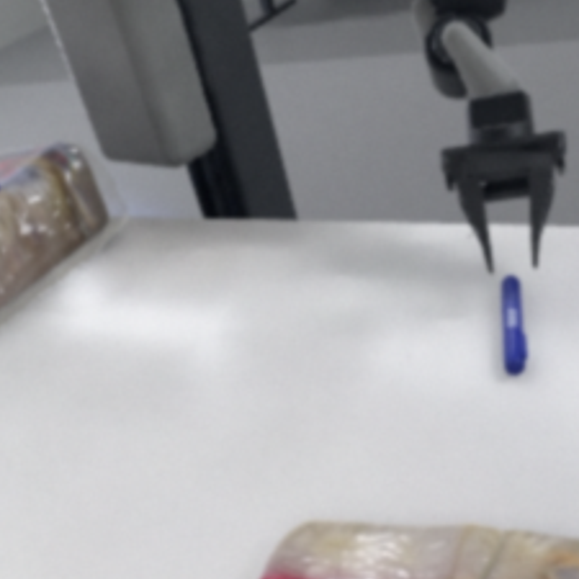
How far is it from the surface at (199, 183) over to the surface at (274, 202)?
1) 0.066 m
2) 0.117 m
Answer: 2
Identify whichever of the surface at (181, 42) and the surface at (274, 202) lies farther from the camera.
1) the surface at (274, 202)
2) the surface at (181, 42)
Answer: 1
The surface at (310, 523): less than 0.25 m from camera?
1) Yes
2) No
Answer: 2
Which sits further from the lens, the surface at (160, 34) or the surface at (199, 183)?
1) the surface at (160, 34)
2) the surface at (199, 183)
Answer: 2
